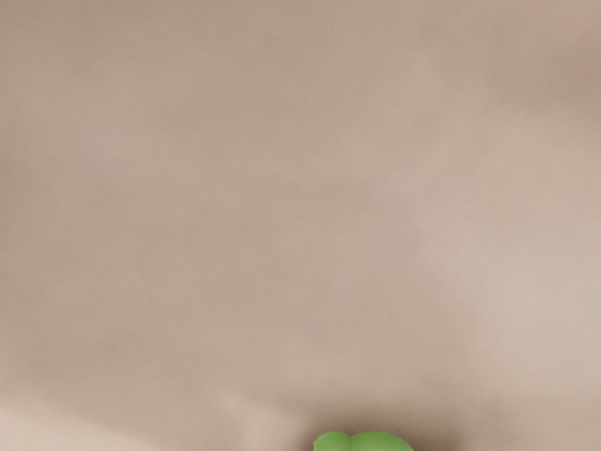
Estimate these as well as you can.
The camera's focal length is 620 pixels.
How much farther into the scene does pixel (27, 435) lie than pixel (277, 44)? Reply in plain English.
Close to 0.026 metres.
Where along the depth axis is pixel (481, 72), counting from the camera? Reply in plain English.
0.110 metres from the camera.
What's the camera depth reading for pixel (528, 213)? Reply in plain English.
Pixel (528, 213) sits about 0.117 metres away.
Give me the depth of pixel (94, 446). Reply in plain English.
It's about 0.137 metres away.
I'd like to know the distance between pixel (528, 213) and pixel (94, 446). Reply in plain English.
Around 0.112 metres.
distance from camera to pixel (241, 282)? Reply in plain English.
It's about 0.124 metres away.
